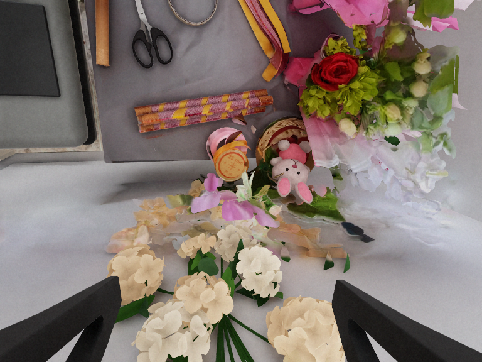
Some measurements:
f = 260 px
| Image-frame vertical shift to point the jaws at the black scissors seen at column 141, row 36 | Up |
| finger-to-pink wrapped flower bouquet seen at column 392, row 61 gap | 407 millimeters |
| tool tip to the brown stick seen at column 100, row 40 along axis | 355 millimeters |
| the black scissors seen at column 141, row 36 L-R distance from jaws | Left by 145 millimeters |
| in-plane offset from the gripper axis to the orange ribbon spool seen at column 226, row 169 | Left by 11 millimeters; down by 55 millimeters |
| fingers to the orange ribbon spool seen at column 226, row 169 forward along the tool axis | 363 millimeters |
